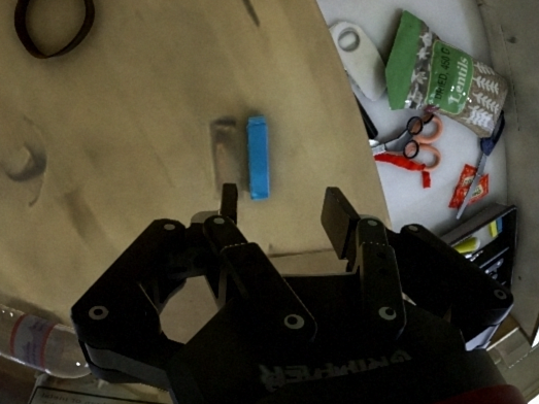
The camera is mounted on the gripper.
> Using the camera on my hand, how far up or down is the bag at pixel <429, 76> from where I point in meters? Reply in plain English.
I'd say 0.060 m up.
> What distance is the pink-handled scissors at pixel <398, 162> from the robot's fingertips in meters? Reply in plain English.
The pink-handled scissors at pixel <398, 162> are 0.318 m away.
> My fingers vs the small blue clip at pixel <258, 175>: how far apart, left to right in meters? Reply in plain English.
About 0.008 m to the left.
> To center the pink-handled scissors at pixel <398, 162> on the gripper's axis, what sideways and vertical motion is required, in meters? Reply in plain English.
In gripper coordinates, pointing the fingers straight at the pink-handled scissors at pixel <398, 162> calls for a shift of 0.209 m to the right and 0.062 m down.
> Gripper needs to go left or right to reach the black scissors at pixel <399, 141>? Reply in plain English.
For the black scissors at pixel <399, 141>, it's right.
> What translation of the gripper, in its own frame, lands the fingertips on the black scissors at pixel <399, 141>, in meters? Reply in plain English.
Using the gripper's own axes, the move from the fingertips to the black scissors at pixel <399, 141> is 0.205 m to the right, 0.032 m down and 0.231 m forward.
